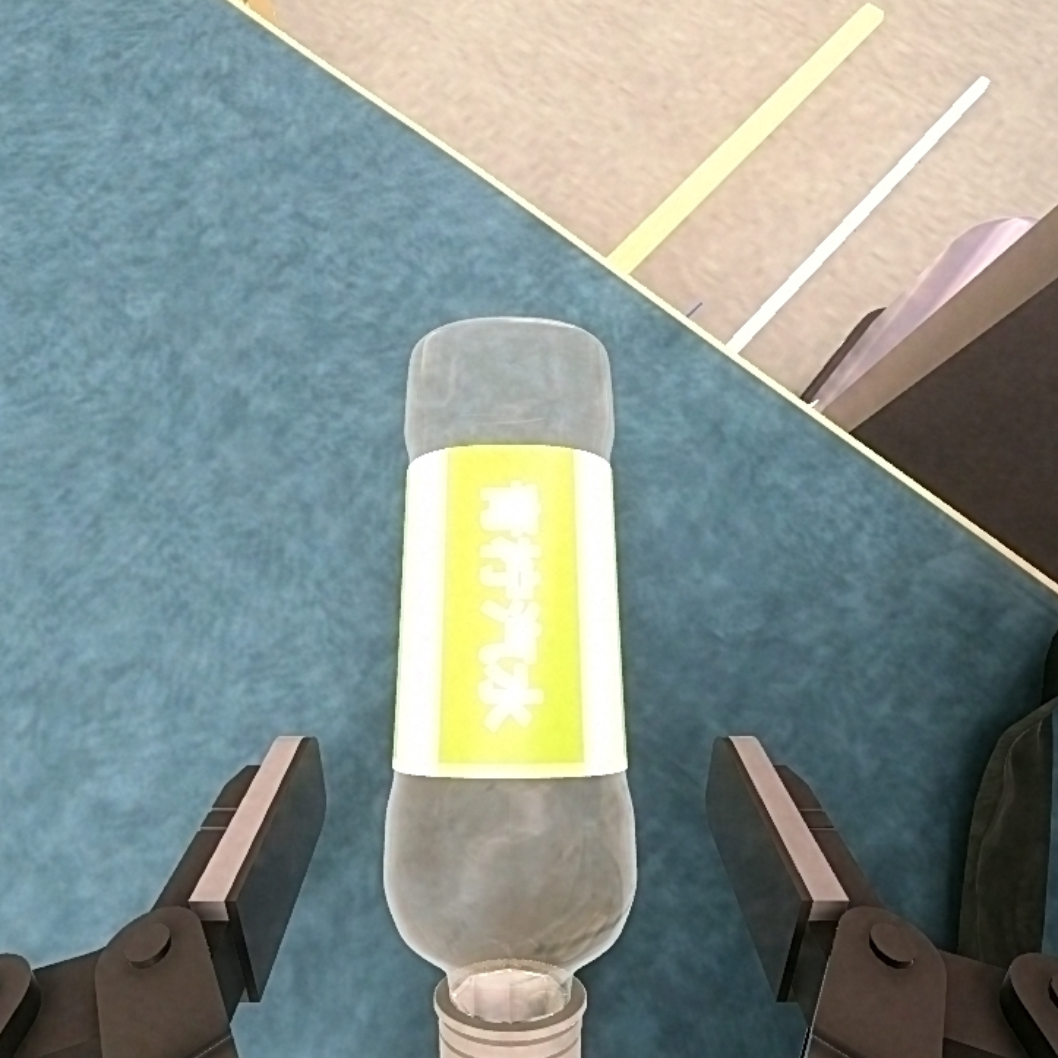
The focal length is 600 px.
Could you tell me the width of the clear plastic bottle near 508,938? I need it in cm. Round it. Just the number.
5

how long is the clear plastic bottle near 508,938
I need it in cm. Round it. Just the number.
15

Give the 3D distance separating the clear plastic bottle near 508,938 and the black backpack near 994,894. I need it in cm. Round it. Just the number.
14

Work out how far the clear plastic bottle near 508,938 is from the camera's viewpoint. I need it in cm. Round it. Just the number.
11

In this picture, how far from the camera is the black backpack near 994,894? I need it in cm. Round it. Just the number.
16

